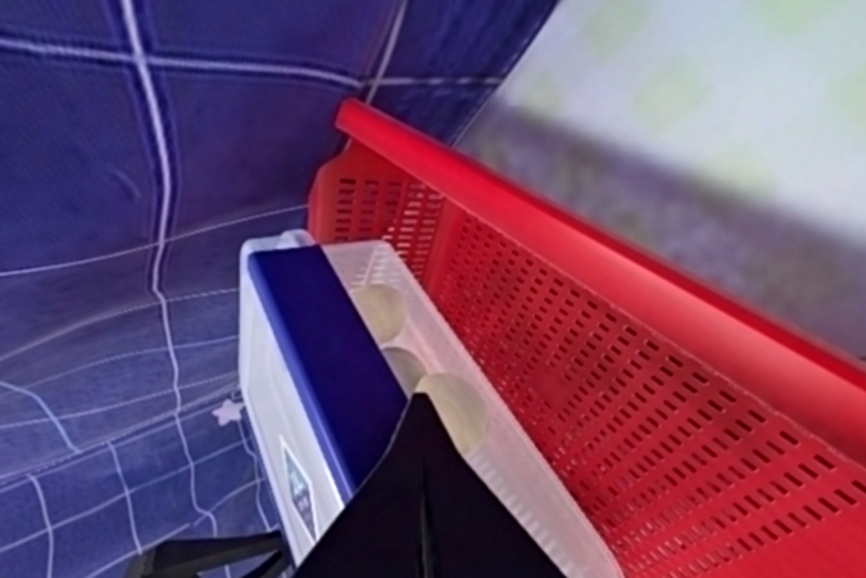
The side-to-side move that centers the gripper on the point at (457,279) is 35 mm to the right.
In the wrist view, the vertical jog that puts the tool tip in line with the point at (335,210) is 21 mm up.
The distance from the fingertips to the point at (541,399) is 168 mm.
Looking down the gripper's axis, the fingertips are behind the point at (457,279) by 180 mm.
Relative to my fingers, the point at (335,210) is on my left.
Looking down the gripper's axis, the fingertips are behind the point at (335,210) by 160 mm.
